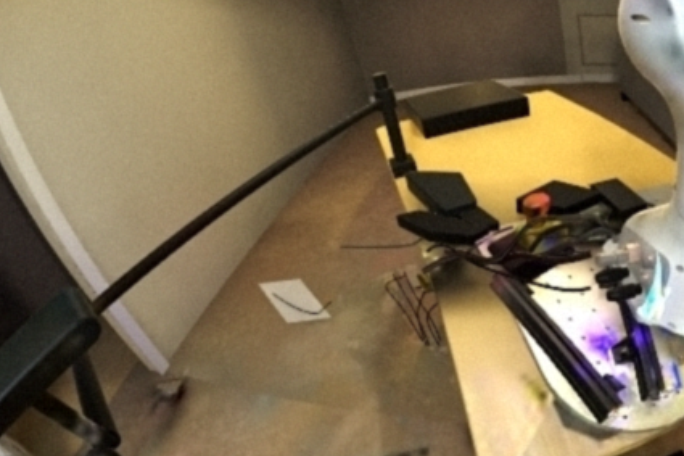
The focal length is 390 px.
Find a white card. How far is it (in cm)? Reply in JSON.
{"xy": [290, 315], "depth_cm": 187.1}
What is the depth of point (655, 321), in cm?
36.9
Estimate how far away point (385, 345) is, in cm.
155.5
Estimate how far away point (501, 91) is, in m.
1.11
